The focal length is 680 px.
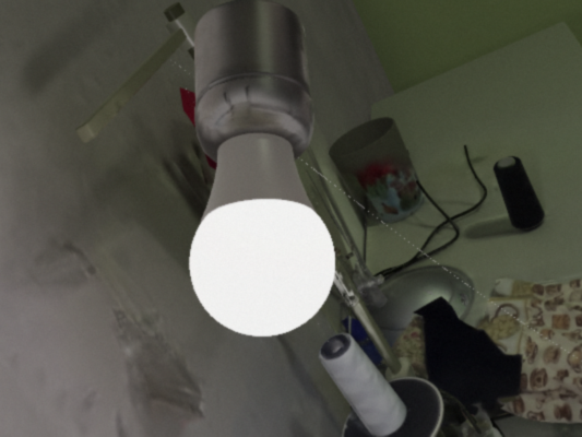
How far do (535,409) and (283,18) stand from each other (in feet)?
2.339

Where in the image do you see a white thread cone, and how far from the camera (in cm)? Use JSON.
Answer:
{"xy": [355, 371], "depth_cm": 69.5}

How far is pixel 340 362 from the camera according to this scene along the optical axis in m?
0.689

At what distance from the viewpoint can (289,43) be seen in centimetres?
30.4

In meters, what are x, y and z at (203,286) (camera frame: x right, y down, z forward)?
(-0.034, 0.027, 0.267)

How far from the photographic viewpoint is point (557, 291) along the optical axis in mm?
962

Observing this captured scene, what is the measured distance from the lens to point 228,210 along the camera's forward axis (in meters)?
0.268

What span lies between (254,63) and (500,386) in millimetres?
693

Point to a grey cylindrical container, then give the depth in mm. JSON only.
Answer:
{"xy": [380, 192], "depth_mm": 1328}

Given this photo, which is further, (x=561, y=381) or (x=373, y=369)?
(x=561, y=381)

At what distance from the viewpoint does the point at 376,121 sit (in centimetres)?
139.7

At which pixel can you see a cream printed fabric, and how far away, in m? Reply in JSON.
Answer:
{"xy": [524, 298], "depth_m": 0.950}

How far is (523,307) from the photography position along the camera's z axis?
933 mm

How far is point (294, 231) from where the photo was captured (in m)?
0.262

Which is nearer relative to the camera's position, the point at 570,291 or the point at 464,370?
the point at 464,370

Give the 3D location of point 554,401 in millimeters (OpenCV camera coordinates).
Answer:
(328, 228, 845)

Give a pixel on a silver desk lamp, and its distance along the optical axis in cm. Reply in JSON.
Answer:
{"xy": [241, 255], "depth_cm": 25.6}

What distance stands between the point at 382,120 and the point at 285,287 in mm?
1164

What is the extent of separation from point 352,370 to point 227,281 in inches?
18.24

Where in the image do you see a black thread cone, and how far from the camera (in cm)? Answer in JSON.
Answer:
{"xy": [510, 174], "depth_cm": 106.9}

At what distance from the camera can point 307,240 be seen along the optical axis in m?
0.263

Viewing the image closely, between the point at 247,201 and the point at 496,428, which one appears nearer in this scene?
the point at 247,201
